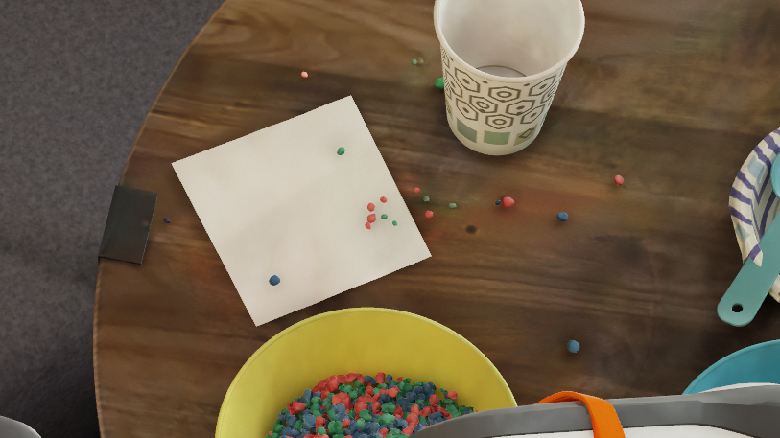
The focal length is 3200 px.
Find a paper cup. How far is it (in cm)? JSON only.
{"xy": [498, 8], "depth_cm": 195.2}
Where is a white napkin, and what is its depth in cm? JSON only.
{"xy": [285, 225], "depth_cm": 195.2}
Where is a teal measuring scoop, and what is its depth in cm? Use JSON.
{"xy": [754, 278], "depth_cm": 189.8}
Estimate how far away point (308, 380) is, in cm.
187.5
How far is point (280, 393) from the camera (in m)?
1.866
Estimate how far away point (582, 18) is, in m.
1.892
